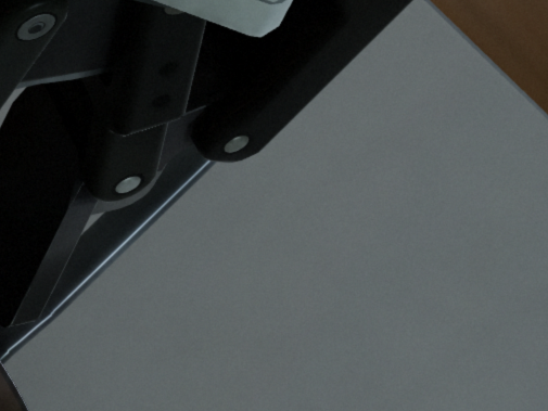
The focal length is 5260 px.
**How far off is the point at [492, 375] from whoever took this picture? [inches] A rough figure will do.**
~42 inches.

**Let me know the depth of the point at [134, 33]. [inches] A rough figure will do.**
~31 inches.

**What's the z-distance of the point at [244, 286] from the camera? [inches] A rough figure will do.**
~42 inches.

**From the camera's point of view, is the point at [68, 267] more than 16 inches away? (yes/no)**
Yes.

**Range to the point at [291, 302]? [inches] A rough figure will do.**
~42 inches.

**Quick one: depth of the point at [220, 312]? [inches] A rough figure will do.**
~42 inches.

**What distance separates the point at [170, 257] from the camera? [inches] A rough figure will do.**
~42 inches.

